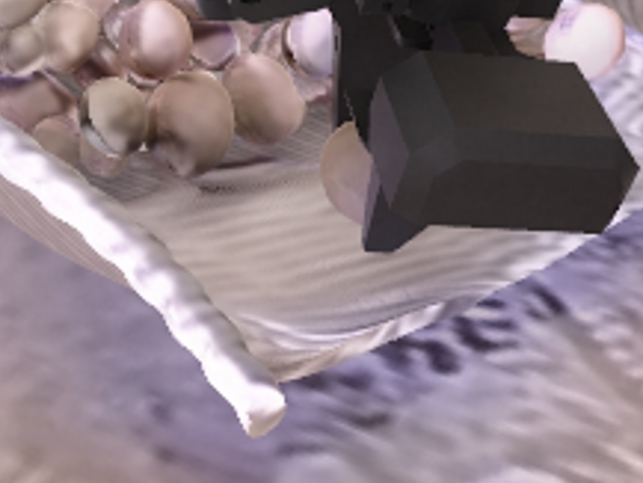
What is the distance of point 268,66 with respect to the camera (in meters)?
0.517

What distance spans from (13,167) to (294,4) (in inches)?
4.78

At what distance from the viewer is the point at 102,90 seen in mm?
486

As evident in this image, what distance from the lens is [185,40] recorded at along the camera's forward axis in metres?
0.532

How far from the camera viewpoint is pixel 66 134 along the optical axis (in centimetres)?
53.5

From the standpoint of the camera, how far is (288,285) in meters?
0.468

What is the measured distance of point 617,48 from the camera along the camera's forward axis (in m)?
0.556

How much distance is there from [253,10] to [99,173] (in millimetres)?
232

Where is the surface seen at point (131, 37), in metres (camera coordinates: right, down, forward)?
(-0.085, -0.092, 0.523)

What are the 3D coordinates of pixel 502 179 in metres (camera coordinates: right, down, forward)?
(0.044, -0.016, 0.301)

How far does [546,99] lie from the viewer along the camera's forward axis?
0.312 metres

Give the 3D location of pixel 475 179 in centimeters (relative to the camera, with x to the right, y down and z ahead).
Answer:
(3.7, -1.6, 29.9)

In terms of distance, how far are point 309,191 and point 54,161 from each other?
0.152 meters

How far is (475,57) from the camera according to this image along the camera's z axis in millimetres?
320

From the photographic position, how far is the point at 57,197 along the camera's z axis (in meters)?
0.374

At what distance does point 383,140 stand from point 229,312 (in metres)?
0.153
